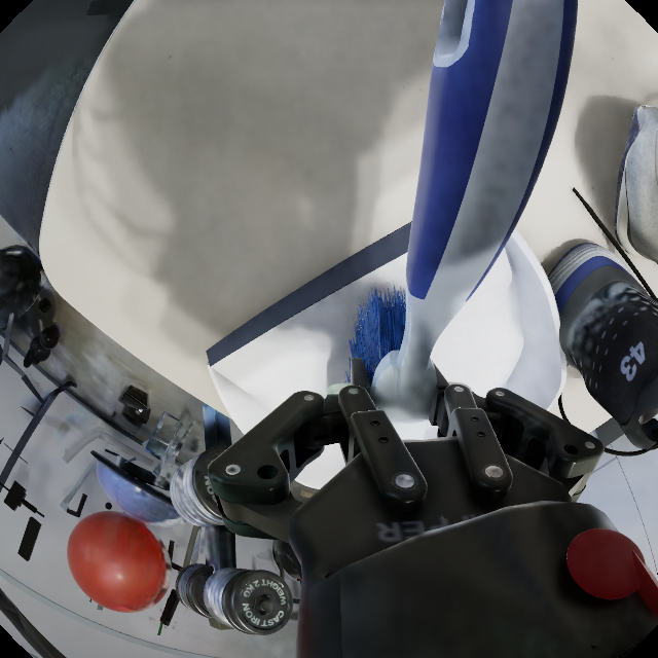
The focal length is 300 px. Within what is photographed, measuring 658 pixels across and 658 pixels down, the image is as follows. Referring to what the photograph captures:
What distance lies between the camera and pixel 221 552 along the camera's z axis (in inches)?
19.09

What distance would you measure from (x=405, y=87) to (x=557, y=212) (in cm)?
11.8

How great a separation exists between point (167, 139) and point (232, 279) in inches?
3.95

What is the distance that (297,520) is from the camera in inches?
2.55

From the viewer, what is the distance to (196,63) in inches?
4.29

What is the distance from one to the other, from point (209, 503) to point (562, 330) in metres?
0.574

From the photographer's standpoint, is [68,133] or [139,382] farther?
[139,382]

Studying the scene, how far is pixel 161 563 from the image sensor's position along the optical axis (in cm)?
99.6

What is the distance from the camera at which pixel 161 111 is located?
0.125 meters

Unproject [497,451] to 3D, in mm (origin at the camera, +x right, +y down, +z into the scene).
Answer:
(50, 36, 76)

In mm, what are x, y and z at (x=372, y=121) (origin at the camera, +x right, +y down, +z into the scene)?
(22, -105, 129)

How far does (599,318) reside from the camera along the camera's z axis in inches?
4.72

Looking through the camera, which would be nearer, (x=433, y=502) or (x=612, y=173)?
(x=433, y=502)

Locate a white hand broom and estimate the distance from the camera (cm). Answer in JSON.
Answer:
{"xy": [496, 46], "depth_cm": 2.8}

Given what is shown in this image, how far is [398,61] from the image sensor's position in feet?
0.353

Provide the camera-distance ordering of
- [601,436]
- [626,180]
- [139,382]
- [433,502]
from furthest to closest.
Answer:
[139,382], [601,436], [626,180], [433,502]

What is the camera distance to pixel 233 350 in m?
0.215

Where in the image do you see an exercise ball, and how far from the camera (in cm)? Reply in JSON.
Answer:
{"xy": [134, 557], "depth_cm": 88.7}

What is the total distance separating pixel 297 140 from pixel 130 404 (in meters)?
1.909
